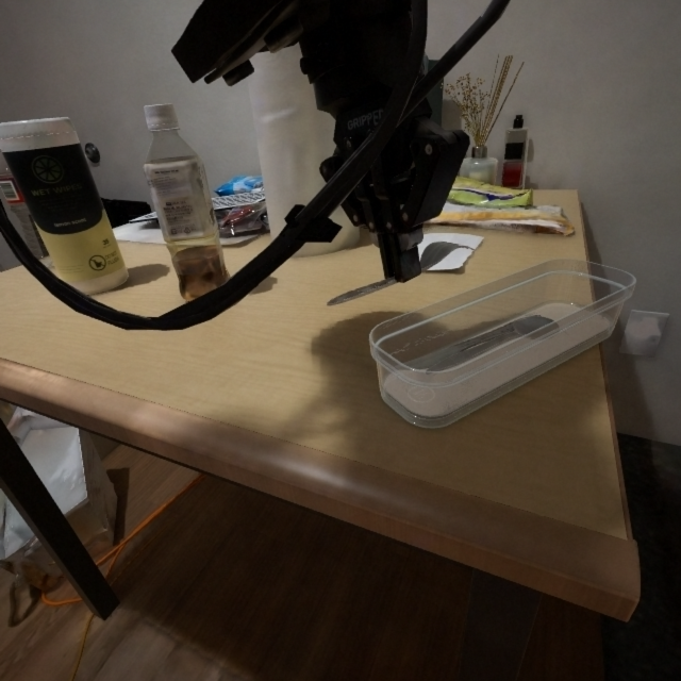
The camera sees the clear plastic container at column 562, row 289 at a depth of 41 cm.
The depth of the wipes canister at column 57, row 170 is 49 cm.
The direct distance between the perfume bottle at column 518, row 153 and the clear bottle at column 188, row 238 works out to 73 cm.
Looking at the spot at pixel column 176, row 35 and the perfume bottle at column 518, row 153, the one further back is the spot at pixel column 176, row 35.
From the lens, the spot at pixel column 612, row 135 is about 83 cm away.
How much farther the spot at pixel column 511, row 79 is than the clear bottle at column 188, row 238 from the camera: 38 cm.
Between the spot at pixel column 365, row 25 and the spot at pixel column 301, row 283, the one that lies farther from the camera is the spot at pixel column 301, row 283.
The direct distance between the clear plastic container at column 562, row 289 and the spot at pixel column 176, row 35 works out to 125 cm.
